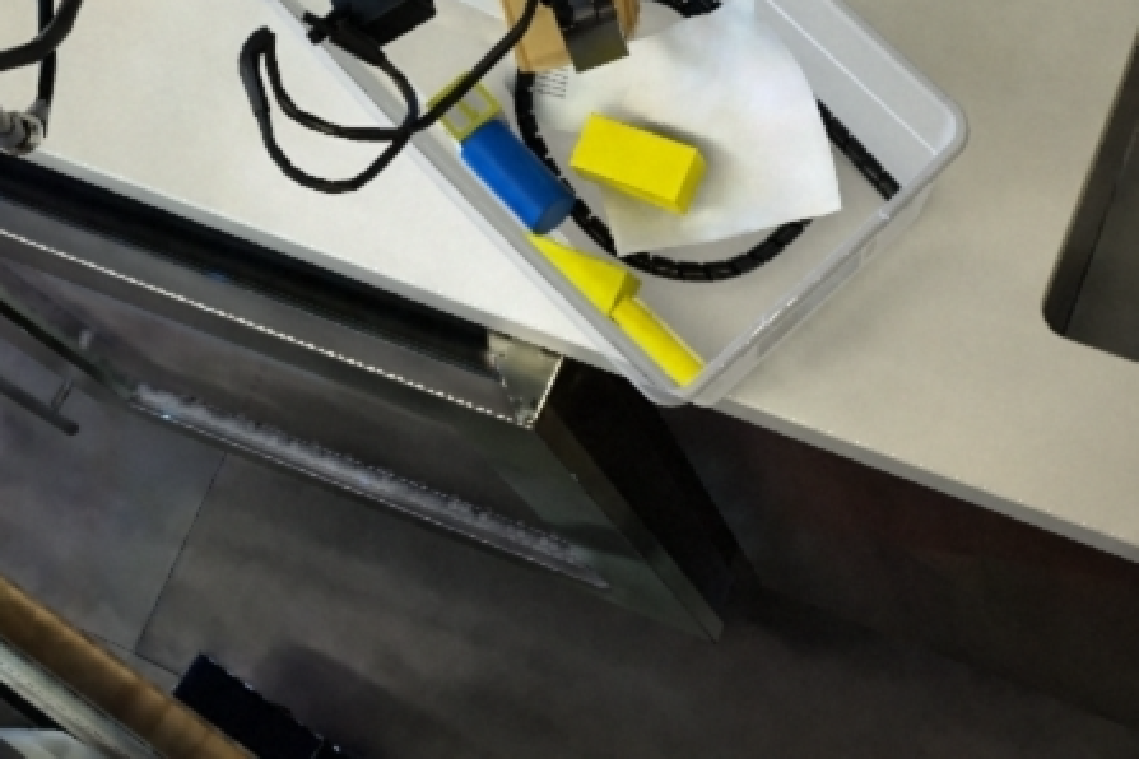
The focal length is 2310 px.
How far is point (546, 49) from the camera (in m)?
1.138
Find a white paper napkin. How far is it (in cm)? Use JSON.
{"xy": [742, 103], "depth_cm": 119.2}
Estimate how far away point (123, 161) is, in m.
1.282
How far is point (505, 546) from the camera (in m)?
1.852
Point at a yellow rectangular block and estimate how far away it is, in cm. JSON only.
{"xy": [625, 148], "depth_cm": 118.2}
